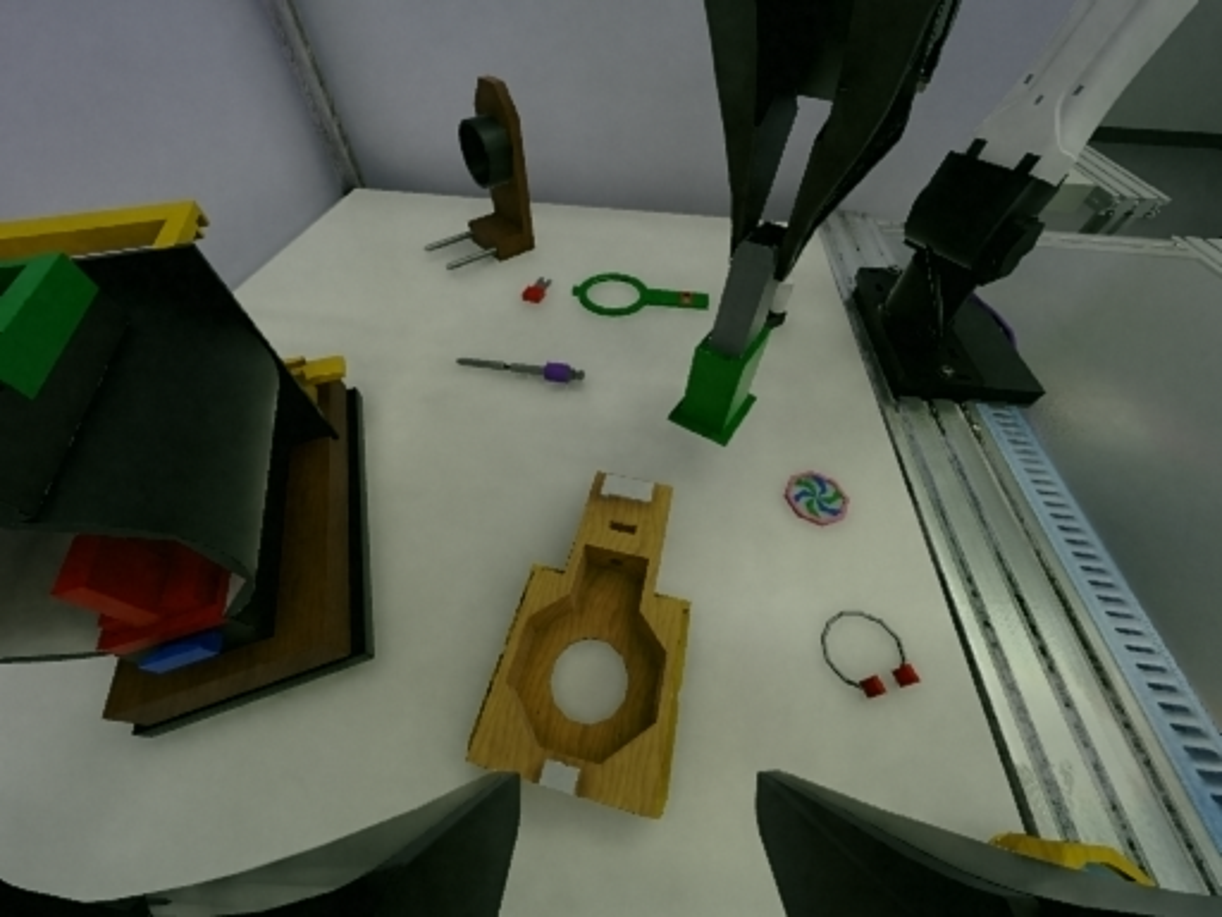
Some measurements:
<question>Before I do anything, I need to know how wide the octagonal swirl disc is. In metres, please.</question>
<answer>0.048 metres</answer>
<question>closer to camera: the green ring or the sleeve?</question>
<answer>The sleeve</answer>
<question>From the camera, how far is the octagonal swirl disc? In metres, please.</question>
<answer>0.336 metres</answer>
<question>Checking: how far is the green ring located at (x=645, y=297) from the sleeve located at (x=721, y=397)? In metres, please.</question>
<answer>0.273 metres</answer>
